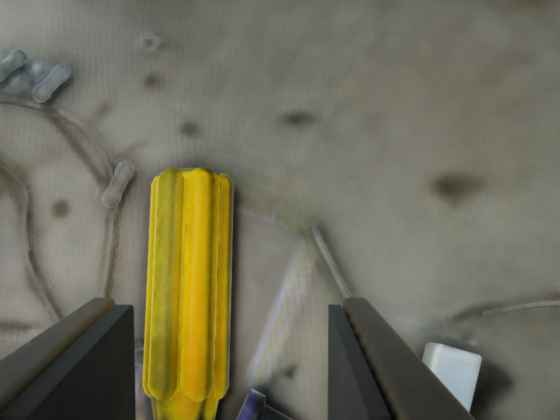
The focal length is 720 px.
Question: As seen in the photo, which lies farther from the camera: the yellow screwdriver at [192, 365] or the point at [20, 195]?
(1) the yellow screwdriver at [192, 365]
(2) the point at [20, 195]
Answer: 2

Question: Give me the depth of the point at [399, 46].
(1) 10 centimeters
(2) 17 centimeters
(3) 4 centimeters
(4) 6 centimeters
Answer: 2

Question: distance camera the point at [514, 270]
(1) 2 centimeters
(2) 16 centimeters
(3) 4 centimeters
(4) 8 centimeters
Answer: 2

Question: Depth estimate for the point at [213, 205], please.
(1) 9 centimeters
(2) 25 centimeters
(3) 15 centimeters
Answer: 3

